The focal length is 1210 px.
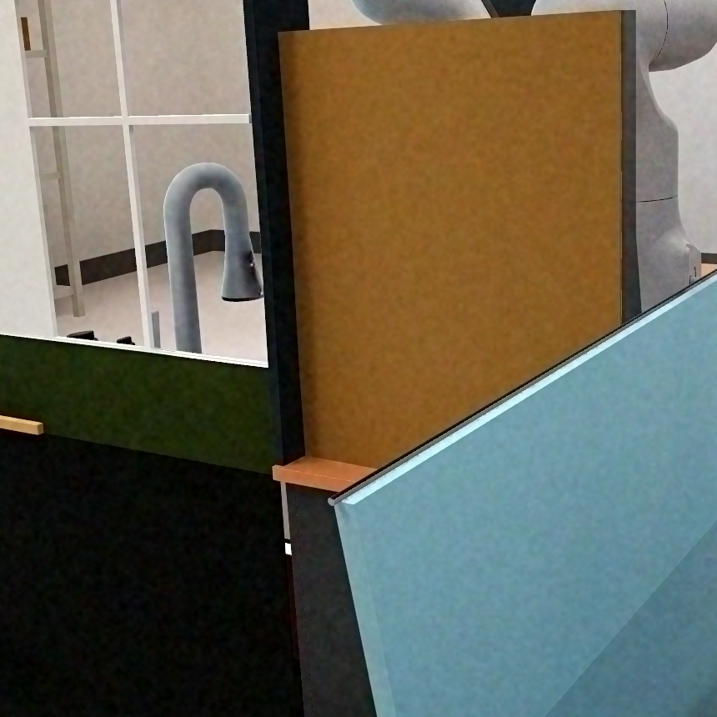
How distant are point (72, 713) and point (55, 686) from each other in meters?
0.037

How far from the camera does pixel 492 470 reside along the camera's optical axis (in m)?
0.679

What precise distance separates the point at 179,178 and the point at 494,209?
0.389 m

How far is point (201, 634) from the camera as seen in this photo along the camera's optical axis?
4.193ft

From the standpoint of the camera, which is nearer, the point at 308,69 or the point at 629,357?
the point at 629,357

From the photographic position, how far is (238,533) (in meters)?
1.213

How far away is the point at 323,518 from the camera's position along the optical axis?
45.32 inches

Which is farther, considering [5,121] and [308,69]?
[5,121]

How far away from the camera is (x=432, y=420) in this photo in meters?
1.081

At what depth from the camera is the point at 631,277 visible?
99.2cm

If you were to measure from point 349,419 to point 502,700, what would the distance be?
0.493m

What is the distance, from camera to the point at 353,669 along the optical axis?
1178 mm

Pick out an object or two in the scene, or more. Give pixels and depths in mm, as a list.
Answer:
- tap spout (187, 318): 1262 mm

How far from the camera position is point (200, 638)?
1.280m

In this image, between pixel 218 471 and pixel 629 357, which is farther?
pixel 218 471

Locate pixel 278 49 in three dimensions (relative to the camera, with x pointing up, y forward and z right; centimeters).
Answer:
(27.7, 108.2, -7.1)

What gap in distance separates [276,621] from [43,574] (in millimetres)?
337

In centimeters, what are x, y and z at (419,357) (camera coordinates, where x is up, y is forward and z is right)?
(0.1, 107.3, 5.4)
